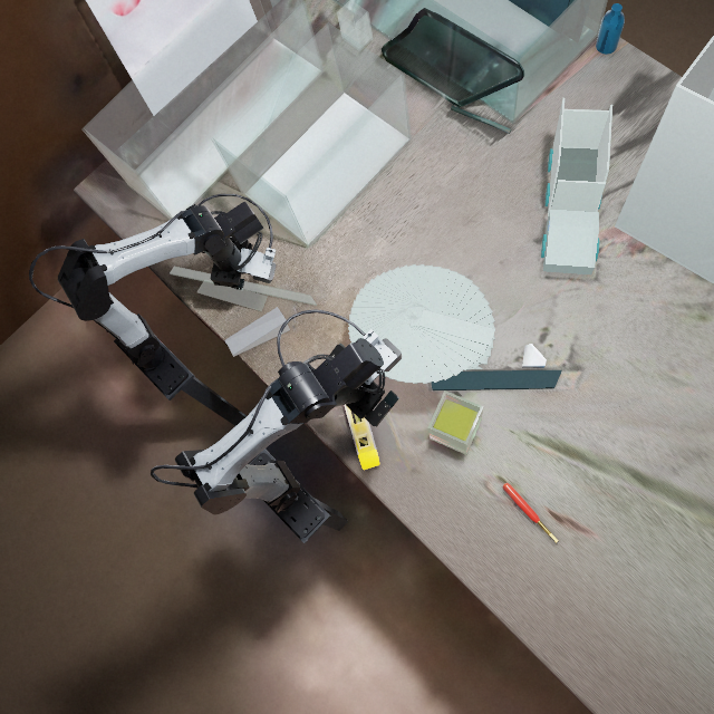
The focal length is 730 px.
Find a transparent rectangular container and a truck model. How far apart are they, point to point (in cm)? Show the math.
Transparent rectangular container: at (327, 160), depth ≈ 155.0 cm
Truck model: at (565, 241), depth ≈ 156.1 cm
Offset in the image plane ≈ 53.6 cm
Depth offset = 156.1 − 155.0 = 1.1 cm
Total distance = √(offset in the image plane² + depth offset²) = √(53.6² + 1.1²) = 53.6 cm
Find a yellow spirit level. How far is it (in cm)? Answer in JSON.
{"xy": [367, 455], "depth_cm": 156.7}
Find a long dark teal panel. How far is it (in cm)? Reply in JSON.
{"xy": [466, 382], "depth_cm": 159.0}
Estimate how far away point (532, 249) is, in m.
1.670
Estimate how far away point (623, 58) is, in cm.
178.2
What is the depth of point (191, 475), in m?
1.209
